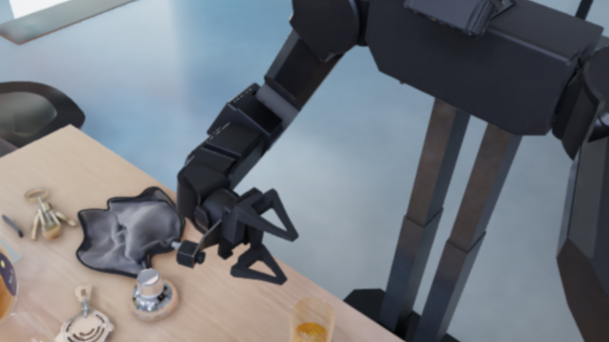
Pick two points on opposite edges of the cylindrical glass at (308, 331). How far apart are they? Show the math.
Real size ≈ 7.3 cm
Opposite edges: (289, 331), (333, 331)
Size in pixels = 333 - 289 = 44 px
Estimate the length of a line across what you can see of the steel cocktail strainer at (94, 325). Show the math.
Real size ≈ 7.1 cm
Opposite edges: (73, 316), (111, 332)
Size in pixels = sqrt((111 - 73)^2 + (332 - 316)^2) = 41 px
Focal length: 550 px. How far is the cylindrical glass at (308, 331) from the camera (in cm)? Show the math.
Distance from the camera = focal length * real size / size in pixels = 550 * 7.3 / 44 = 91.2 cm
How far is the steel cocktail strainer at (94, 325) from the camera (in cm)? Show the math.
Distance from the camera = focal length * real size / size in pixels = 550 * 7.1 / 41 = 95.2 cm
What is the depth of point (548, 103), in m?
0.618
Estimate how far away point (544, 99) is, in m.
0.619
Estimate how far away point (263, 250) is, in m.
0.828
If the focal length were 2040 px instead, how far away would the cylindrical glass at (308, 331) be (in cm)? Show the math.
Distance from the camera = focal length * real size / size in pixels = 2040 * 7.3 / 44 = 338.5 cm
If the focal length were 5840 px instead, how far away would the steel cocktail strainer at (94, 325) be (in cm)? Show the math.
Distance from the camera = focal length * real size / size in pixels = 5840 * 7.1 / 41 = 1011.3 cm
